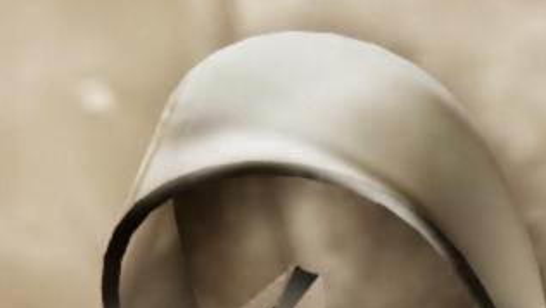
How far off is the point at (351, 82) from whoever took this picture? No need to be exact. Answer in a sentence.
It's 5 inches away.
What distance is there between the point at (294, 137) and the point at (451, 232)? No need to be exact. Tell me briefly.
1 inch or so.
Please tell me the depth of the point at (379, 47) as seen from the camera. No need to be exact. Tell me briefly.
6 inches or so.
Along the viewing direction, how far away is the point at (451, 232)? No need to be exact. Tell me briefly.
About 5 inches.
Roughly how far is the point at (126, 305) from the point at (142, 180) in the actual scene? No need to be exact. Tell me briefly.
Just about 1 inch.
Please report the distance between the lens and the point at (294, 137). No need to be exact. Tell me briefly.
5 inches.
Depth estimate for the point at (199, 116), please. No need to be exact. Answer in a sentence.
The point at (199, 116) sits about 5 inches away.
